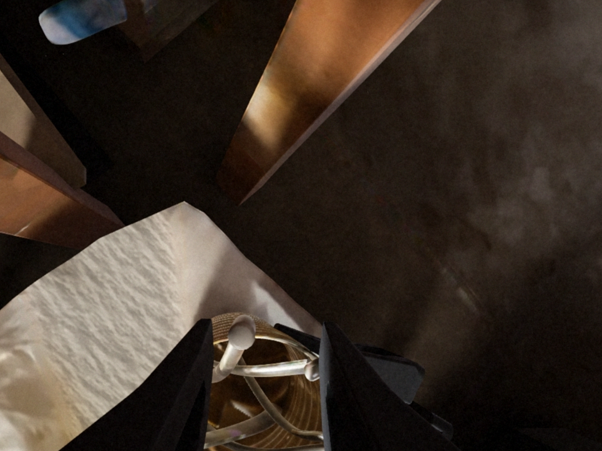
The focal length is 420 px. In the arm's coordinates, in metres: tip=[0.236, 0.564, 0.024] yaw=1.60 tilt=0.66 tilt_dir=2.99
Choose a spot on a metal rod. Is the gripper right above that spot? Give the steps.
Metal rod: pixel (309, 436)
Going straight down, the gripper lands at: (255, 325)
Offset right in the picture ≈ 0.033 m
Offset up in the picture ≈ -0.057 m
Picture right, in the arm's axes = (cos(yaw), sin(yaw)) = (cos(1.60), sin(1.60)) = (-0.029, 1.000)
Picture up, in the arm's axes = (-sin(yaw), cos(yaw)) = (-1.000, -0.029)
Move = offset right × picture right + offset up × picture up = 0.033 × (-0.029, 1.000) + (-0.057) × (-1.000, -0.029) = (0.056, 0.035) m
Target = tip + move = (0.236, 0.564) + (0.056, 0.035) = (0.292, 0.599) m
Length of the move = √(0.056² + 0.035²) = 0.066 m
Lined up (within 0.02 m)? 0.066 ≥ 0.02, so no
